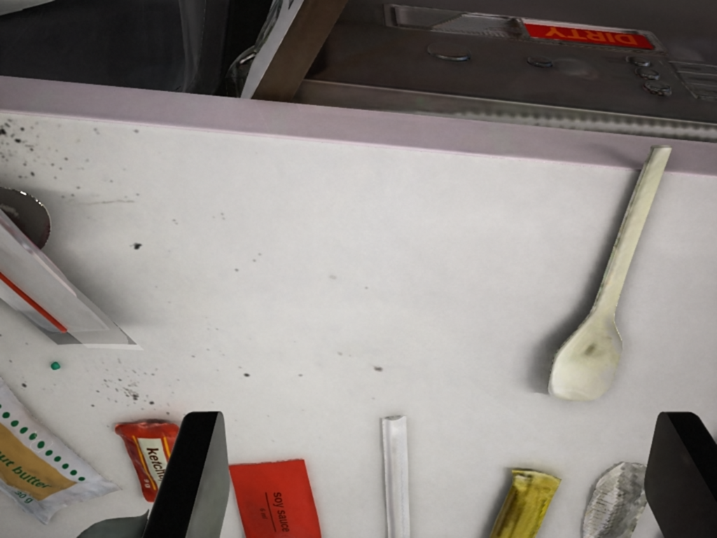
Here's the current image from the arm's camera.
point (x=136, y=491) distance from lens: 481 mm
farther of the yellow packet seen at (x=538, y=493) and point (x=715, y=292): the yellow packet seen at (x=538, y=493)
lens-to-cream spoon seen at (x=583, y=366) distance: 420 mm
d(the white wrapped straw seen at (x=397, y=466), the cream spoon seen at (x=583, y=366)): 124 mm
